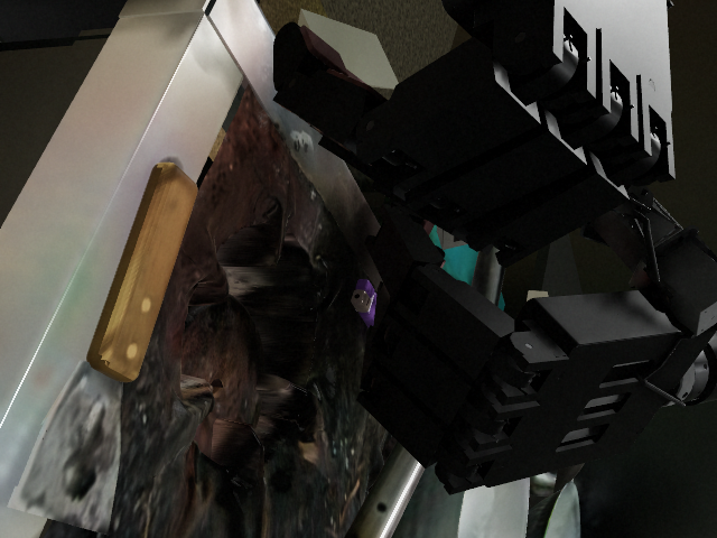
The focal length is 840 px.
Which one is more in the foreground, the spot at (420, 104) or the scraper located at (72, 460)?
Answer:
the spot at (420, 104)
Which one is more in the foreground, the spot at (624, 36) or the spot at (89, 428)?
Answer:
the spot at (624, 36)
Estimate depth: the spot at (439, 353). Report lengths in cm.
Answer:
43.5 centimeters
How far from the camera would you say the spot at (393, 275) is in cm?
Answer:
45.3 centimeters
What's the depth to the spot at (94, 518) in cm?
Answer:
40.2 centimeters
